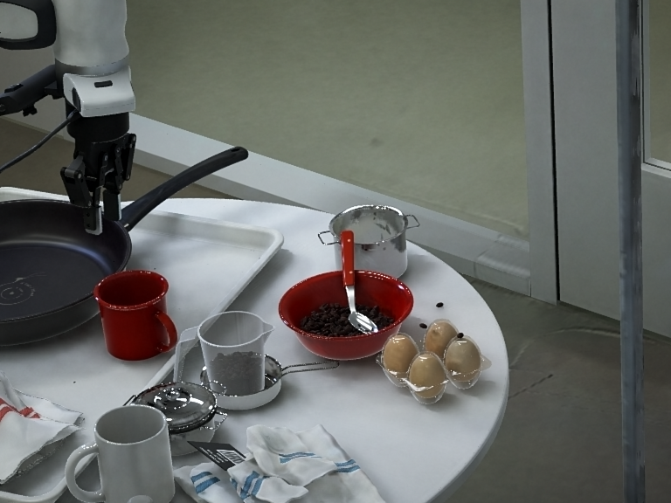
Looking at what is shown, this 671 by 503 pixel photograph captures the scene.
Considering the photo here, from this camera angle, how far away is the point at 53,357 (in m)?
3.293

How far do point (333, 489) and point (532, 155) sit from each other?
1723mm

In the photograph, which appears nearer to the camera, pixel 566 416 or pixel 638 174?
pixel 638 174

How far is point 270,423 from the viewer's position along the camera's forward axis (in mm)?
3145

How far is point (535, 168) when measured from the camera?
4.619m

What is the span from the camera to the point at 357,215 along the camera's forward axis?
3451 millimetres

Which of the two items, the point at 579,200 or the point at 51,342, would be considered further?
the point at 579,200

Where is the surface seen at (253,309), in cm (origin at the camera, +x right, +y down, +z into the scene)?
(-10.2, 7.3, 337.4)

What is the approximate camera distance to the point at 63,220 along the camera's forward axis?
3530 millimetres

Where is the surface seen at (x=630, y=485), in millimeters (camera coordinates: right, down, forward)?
(320, 253, 2916)

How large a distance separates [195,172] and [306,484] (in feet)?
2.301

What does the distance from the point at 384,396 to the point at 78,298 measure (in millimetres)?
459

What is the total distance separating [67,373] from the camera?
3.259 metres

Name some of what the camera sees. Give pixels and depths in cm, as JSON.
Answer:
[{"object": "red bowl", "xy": [291, 306], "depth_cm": 328.9}, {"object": "white mug", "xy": [121, 453], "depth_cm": 295.9}, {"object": "red-handled spoon", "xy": [348, 241], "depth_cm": 334.7}, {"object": "clear plastic cup", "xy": [224, 365], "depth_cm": 315.3}, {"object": "red cup", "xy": [127, 320], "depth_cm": 323.9}]

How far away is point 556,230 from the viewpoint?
465.6cm

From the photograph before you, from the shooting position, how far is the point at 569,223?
462.5 cm

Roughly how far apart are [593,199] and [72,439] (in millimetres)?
1643
